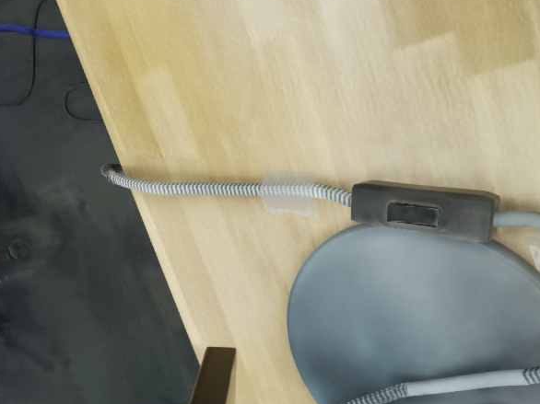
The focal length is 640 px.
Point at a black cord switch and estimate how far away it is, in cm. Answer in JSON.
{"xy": [396, 214], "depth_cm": 27.2}
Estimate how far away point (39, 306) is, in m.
1.826
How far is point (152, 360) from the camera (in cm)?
164.6
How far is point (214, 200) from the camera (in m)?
0.353
